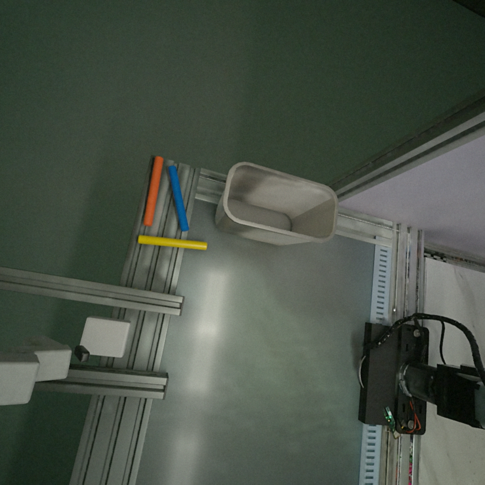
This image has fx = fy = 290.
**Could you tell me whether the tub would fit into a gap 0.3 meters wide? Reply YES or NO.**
YES

